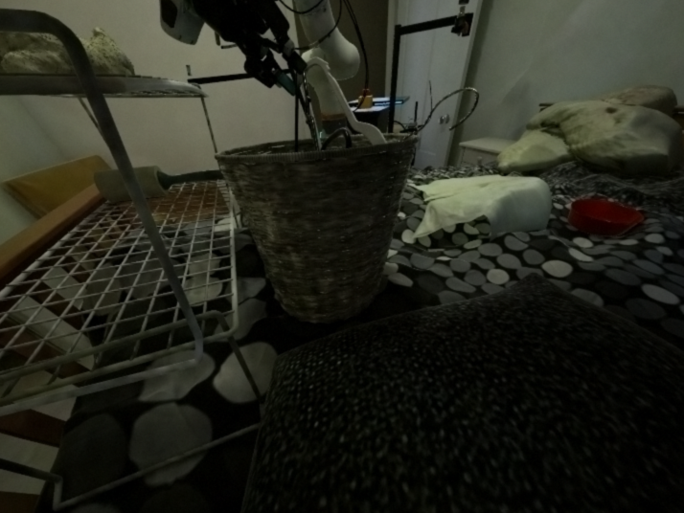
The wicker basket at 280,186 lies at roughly 22.8 cm from the camera.
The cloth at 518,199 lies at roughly 53.5 cm from the camera.
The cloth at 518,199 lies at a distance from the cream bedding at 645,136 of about 64.4 cm.
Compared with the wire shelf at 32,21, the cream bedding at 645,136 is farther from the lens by 66.8 cm.
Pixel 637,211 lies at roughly 53.2 cm from the camera.
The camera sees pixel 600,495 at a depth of 13.8 cm.
